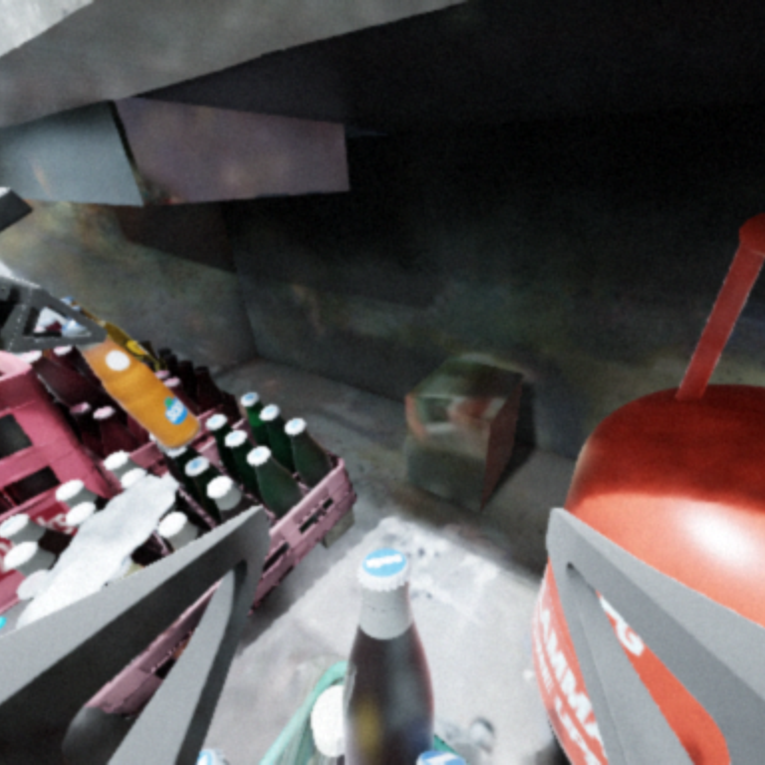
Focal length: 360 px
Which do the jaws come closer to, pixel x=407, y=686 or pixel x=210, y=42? pixel x=407, y=686
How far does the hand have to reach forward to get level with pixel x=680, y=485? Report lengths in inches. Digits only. 4.3
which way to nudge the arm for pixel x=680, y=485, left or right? right
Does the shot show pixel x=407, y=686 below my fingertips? yes
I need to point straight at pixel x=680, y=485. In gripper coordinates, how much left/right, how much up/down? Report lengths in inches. right: 6.9, then down: 2.7
